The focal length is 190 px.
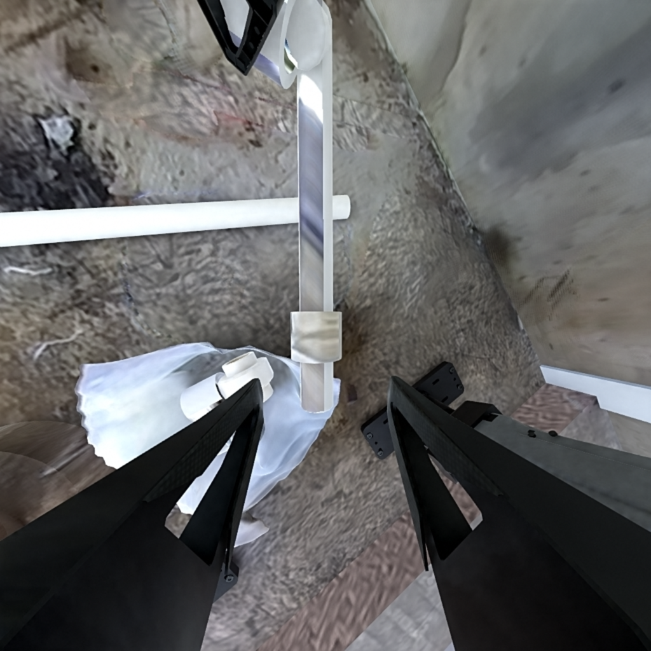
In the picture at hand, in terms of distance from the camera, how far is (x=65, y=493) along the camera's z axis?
19.3 centimetres

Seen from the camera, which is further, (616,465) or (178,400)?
(178,400)

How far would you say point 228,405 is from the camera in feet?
0.235

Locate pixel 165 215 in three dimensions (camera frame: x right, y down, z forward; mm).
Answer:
(-178, -122, 214)

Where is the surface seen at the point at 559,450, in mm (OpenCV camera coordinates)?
(155, 83, 127)

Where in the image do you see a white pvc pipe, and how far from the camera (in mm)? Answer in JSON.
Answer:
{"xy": [129, 226], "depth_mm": 209}

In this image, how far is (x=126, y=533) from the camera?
3.5 cm

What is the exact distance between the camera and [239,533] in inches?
8.91

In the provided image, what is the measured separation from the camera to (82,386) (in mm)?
174

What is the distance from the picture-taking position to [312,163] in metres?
0.131

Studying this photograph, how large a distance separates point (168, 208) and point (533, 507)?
323 mm

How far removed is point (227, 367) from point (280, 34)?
0.255m

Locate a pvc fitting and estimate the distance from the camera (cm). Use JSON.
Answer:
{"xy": [309, 344], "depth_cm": 13.3}

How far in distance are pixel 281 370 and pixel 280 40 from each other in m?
0.292

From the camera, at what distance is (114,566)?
0.109ft

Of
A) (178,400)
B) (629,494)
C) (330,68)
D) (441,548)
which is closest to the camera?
(441,548)

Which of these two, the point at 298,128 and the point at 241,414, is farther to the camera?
the point at 298,128

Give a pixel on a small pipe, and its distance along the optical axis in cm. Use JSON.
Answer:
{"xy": [309, 43], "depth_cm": 11.9}

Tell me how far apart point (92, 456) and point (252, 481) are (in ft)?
0.607

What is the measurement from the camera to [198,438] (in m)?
0.055
